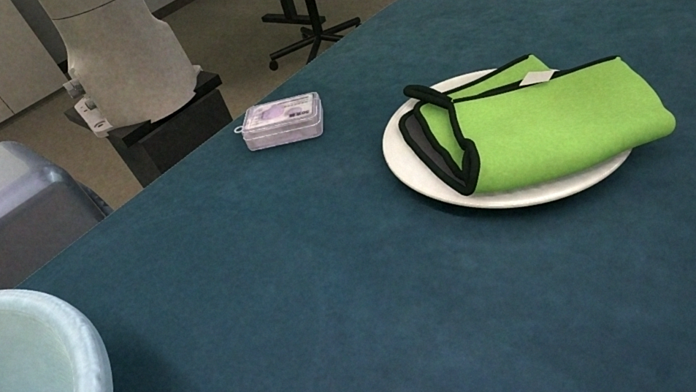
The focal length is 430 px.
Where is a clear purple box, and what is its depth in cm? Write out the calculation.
Pixel: (286, 113)
Edge pixels: (236, 133), (322, 112)
Span in the image = √((322 − 236)² + (133 − 112)²) = 89 px
Physical span ≈ 10.2 cm
Depth = focal length × physical span / span in the image = 430 × 10.2 / 89 = 49.3 cm
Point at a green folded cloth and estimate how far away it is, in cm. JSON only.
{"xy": [561, 137], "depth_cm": 31.1}
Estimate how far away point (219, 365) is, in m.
0.299
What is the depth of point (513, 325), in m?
0.267
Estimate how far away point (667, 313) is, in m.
0.249
